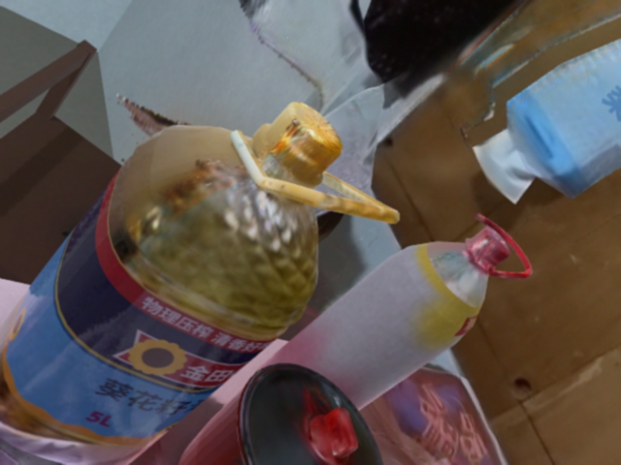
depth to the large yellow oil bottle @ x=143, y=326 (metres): 0.38
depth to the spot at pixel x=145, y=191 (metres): 0.36
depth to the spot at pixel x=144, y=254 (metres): 0.35
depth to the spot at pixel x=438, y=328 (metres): 0.54
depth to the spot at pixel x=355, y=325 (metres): 0.57
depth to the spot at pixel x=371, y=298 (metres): 0.57
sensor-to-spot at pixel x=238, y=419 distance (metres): 0.48
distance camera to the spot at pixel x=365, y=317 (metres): 0.57
